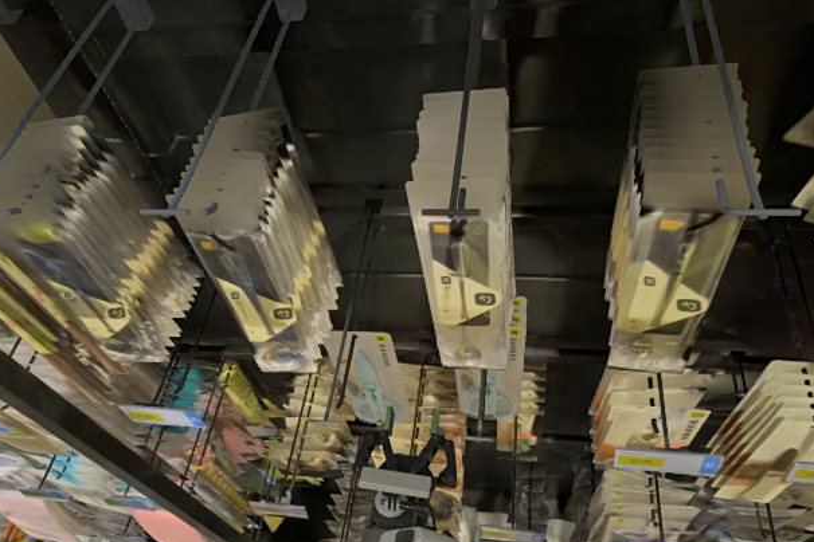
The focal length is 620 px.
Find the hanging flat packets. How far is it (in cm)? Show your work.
Position in the image: (70, 260)
Edge pixels: (46, 295), (145, 194)
Apparent span = √((145 − 46)² + (295 − 194)²) = 141 px
Real span ≈ 14.3 cm
Depth = focal length × real span ÷ apparent span = 620 × 14.3 ÷ 141 = 62.9 cm
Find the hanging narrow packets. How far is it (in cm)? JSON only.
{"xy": [288, 277], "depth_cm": 57.9}
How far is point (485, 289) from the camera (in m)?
0.554
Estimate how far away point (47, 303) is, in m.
0.792
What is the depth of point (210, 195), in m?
0.489
